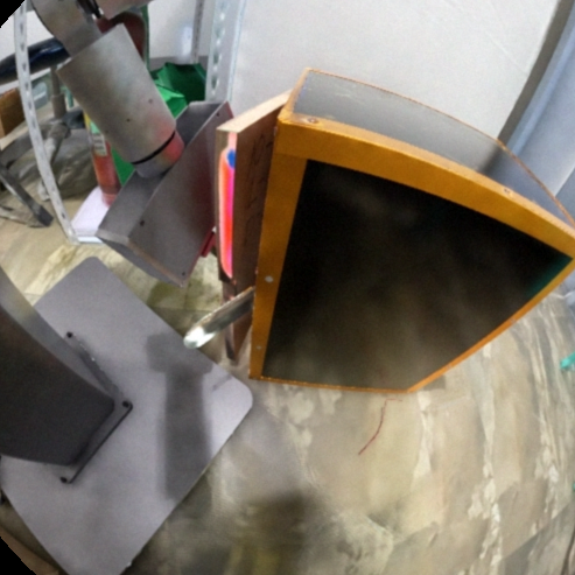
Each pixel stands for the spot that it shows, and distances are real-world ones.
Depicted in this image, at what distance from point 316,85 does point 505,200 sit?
0.620 feet

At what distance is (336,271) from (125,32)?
0.227 metres

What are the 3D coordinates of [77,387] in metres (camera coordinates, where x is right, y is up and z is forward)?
(-0.255, -0.120, 0.251)

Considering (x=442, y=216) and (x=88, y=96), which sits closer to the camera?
(x=88, y=96)

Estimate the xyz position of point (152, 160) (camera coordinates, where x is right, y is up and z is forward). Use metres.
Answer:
(-0.096, 0.087, 0.163)

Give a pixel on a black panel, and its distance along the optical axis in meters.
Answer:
(380, 188), 0.153 meters

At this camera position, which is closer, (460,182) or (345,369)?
(460,182)

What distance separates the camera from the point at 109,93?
10.5cm

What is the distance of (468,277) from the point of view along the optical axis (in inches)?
8.00

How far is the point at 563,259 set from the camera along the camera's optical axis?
16.5 centimetres

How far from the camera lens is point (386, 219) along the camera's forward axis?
0.561 ft

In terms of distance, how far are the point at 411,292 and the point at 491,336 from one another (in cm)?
17.0

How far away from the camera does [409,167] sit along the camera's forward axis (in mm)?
136

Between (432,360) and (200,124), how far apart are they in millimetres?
396

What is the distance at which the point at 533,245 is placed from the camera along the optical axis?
162mm

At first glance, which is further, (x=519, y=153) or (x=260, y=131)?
(x=519, y=153)

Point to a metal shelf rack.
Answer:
(81, 222)

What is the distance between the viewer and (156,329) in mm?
450

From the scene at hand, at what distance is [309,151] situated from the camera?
13.8 centimetres
